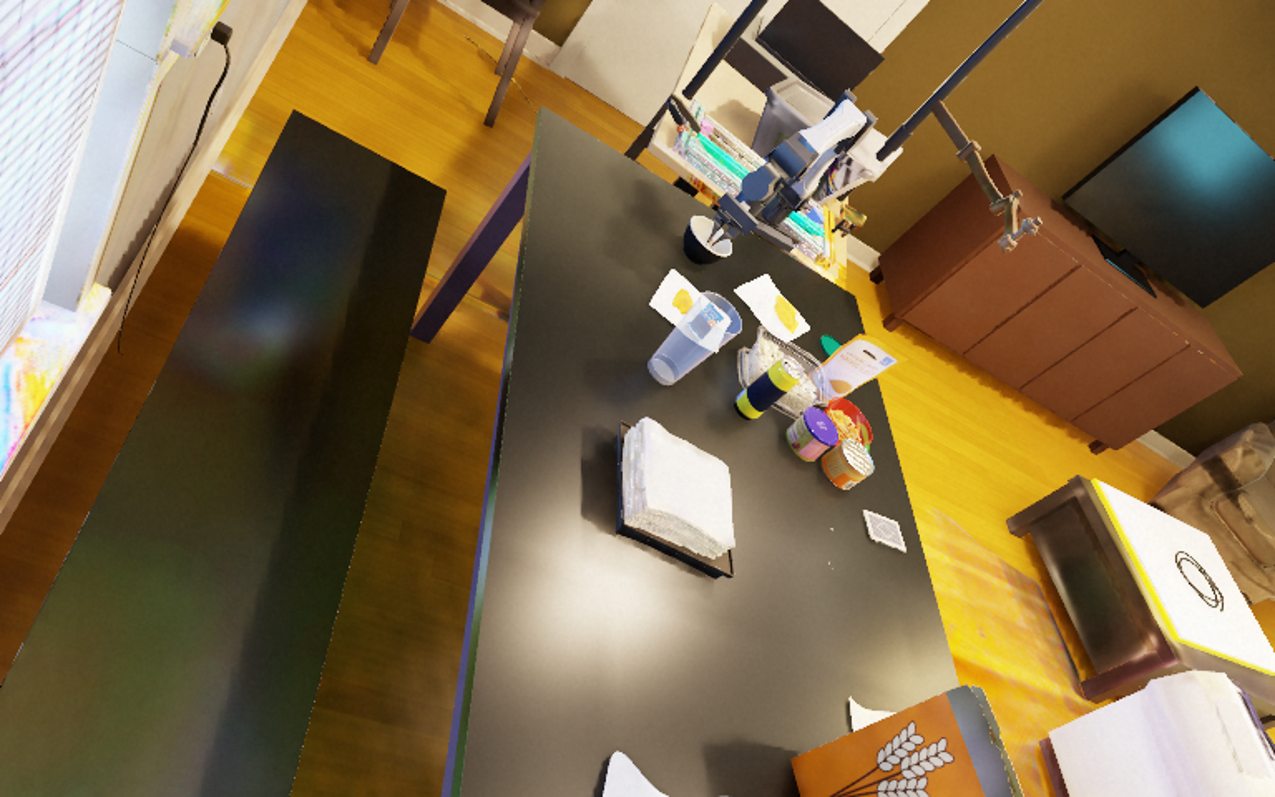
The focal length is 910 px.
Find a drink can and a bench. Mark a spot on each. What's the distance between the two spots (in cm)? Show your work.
Drink can: at (767, 382), depth ~ 168.1 cm
Bench: at (297, 377), depth ~ 154.3 cm
Offset in the image plane ~ 82.0 cm
Depth offset = 168.1 - 154.3 = 13.8 cm
Straight-line distance = sqrt(offset in the image plane**2 + depth offset**2) = sqrt(82.0**2 + 13.8**2) = 83.2 cm
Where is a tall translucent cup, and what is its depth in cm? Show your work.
Position in the image: (699, 329)
Edge pixels: (655, 378), (730, 303)
Span in pixels = sqrt((730 - 655)**2 + (378 - 303)**2) = 106 px
Actual span ~ 19.1 cm
Distance = focal length * actual span / span in pixels = 910 * 19.1 / 106 = 164.0 cm
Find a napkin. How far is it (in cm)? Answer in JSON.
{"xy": [701, 484], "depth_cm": 140.4}
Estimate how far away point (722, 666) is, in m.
1.333
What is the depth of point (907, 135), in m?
2.579
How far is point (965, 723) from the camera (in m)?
1.099
